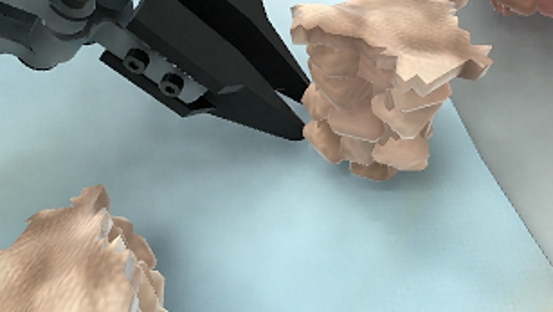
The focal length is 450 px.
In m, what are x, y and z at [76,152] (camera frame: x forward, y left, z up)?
(0.143, 0.065, 0.002)

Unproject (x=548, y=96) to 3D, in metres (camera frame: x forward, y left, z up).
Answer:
(0.132, -0.079, 0.018)

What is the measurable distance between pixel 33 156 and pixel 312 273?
0.317ft

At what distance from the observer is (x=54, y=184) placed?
0.448 ft

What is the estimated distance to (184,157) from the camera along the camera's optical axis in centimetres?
13.8

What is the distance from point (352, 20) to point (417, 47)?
14 mm

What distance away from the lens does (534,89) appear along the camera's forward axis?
0.13m

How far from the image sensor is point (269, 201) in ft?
0.42

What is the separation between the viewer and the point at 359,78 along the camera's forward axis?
0.317 feet

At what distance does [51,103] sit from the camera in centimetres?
15.7

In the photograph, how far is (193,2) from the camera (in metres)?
0.12

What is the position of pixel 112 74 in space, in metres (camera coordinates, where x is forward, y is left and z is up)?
(0.163, 0.062, 0.031)

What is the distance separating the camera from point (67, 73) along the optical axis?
0.543 ft

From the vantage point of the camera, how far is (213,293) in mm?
114
